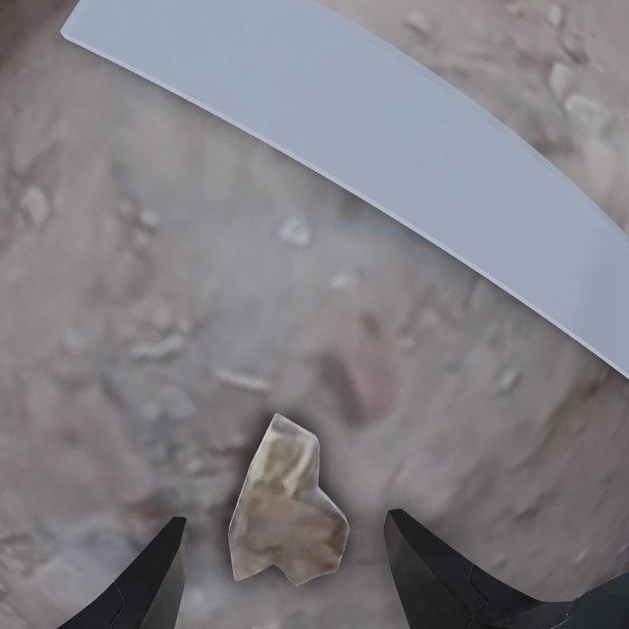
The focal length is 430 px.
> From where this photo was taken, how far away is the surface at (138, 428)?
0.119 m
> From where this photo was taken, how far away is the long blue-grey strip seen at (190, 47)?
0.104 m
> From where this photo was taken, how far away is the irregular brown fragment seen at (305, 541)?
0.124 m
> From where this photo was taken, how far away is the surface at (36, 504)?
0.117 m
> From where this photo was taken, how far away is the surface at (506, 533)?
0.142 m
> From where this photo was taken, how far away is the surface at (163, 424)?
0.120 m
